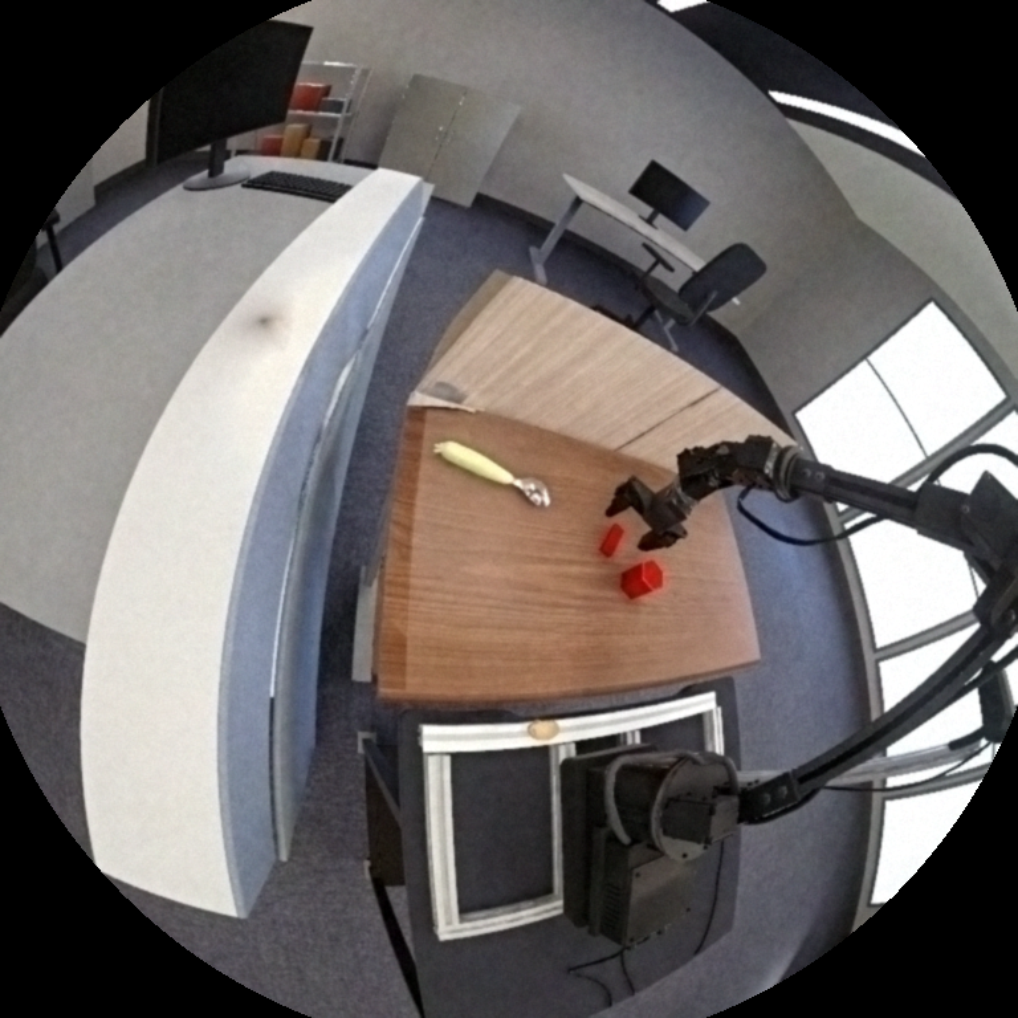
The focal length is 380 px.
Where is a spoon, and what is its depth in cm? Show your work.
Location: (477, 461)
Edges: (440, 443), (549, 498)
Apparent size = sqrt((549 - 440)^2 + (498 - 443)^2) = 122 px
True size: about 14.4 cm
Distance = focal length * true size / apparent size = 380 * 14.4 / 122 = 44.9 cm
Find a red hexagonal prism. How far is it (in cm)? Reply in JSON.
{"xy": [632, 587], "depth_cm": 42.6}
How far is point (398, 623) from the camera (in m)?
0.31
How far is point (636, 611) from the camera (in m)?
0.44
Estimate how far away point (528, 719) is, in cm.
33.8
